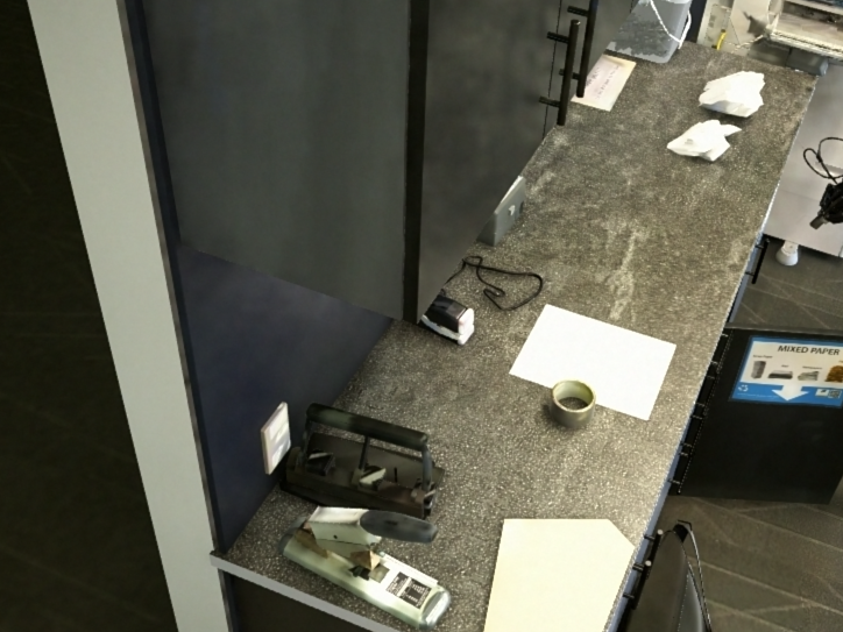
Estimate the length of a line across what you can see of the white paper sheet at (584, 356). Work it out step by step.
True span ≈ 28.1 cm
Opposite edges: (528, 338), (661, 382)
Span in pixels = √((661 - 528)² + (382 - 338)²) = 140 px
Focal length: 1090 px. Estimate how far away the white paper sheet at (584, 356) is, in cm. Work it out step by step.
Depth = focal length × true span / span in pixels = 1090 × 28.1 / 140 = 218.8 cm
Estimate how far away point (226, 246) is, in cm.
132.3
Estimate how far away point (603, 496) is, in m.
1.962
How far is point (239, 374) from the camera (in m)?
1.627
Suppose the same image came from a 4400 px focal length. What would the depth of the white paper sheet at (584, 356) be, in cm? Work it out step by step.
Depth = focal length × true span / span in pixels = 4400 × 28.1 / 140 = 883.1 cm
